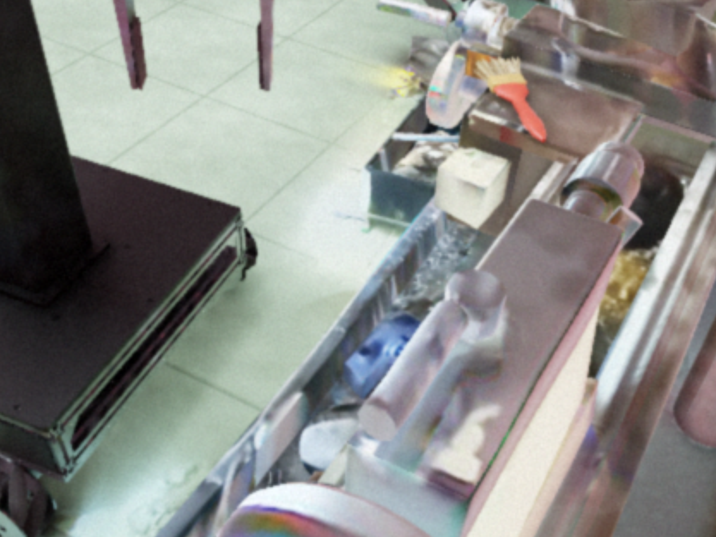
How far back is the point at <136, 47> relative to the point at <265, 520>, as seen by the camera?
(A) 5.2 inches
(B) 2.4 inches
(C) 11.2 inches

(C) 11.2 inches

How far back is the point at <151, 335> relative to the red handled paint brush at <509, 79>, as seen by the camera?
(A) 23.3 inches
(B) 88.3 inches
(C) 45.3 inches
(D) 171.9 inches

(A) 23.3 inches

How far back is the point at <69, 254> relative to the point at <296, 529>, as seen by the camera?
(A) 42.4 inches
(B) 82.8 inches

(A) 42.4 inches

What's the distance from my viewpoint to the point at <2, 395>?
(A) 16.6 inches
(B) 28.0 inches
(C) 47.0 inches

(C) 47.0 inches

